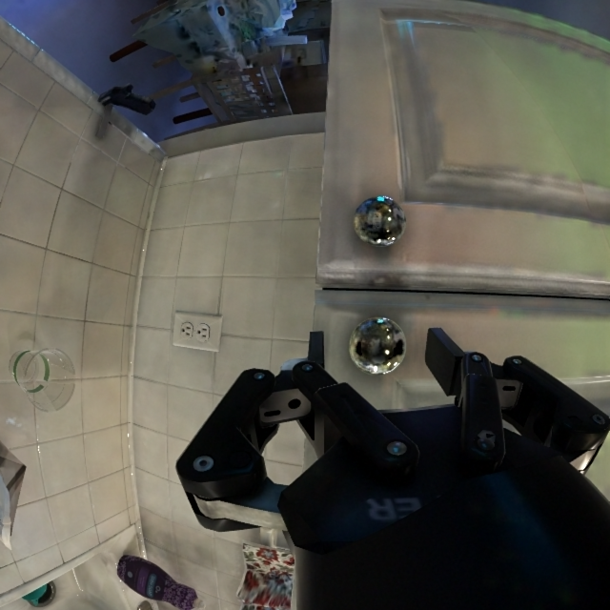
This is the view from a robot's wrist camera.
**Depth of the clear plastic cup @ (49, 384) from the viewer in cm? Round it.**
around 35 centimetres

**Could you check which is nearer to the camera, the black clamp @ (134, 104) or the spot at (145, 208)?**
the black clamp @ (134, 104)

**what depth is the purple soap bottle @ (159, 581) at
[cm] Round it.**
around 43 centimetres

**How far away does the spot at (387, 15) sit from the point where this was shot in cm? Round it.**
around 24 centimetres

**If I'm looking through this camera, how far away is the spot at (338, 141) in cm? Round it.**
around 22 centimetres

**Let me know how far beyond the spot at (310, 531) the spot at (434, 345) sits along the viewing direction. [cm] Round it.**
around 10 centimetres

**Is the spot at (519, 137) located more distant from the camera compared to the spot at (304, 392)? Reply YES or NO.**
YES

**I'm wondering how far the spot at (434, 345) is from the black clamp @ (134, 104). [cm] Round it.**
around 65 centimetres

